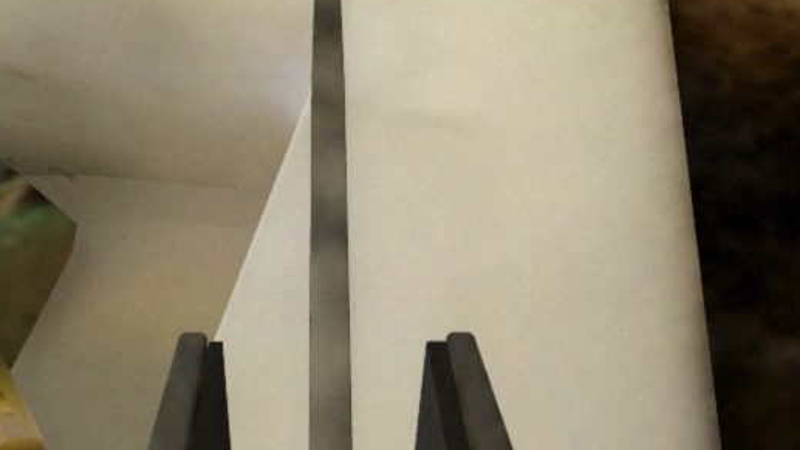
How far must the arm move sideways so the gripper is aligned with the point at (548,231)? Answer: 5.0 cm right
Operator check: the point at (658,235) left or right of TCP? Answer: right
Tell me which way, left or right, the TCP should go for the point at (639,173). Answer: right
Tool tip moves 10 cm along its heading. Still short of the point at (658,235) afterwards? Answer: nope
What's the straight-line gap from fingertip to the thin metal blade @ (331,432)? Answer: around 2.1 cm
